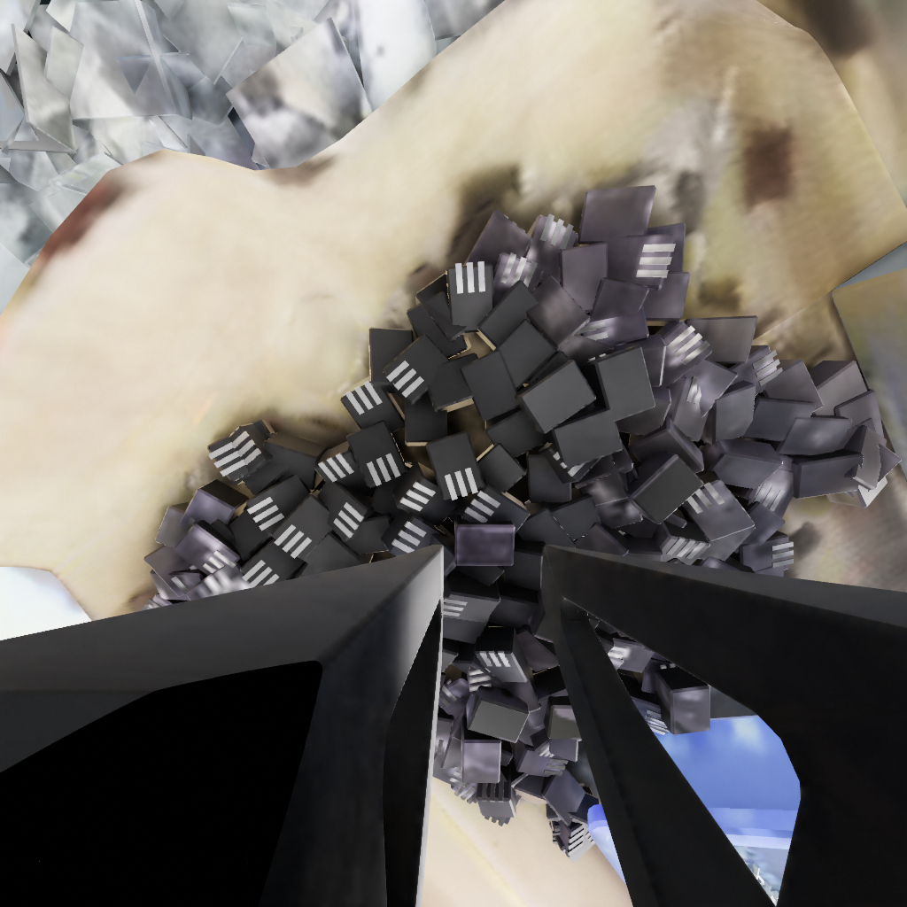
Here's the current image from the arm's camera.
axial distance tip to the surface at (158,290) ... 0.6 cm.
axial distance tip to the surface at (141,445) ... 2.3 cm.
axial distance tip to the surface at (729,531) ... 1.4 cm.
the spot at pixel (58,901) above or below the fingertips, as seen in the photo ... Below.
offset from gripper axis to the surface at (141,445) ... Left 10.7 cm, up 2.9 cm.
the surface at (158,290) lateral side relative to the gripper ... Left.
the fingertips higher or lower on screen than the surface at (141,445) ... Lower.
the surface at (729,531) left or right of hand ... Right.
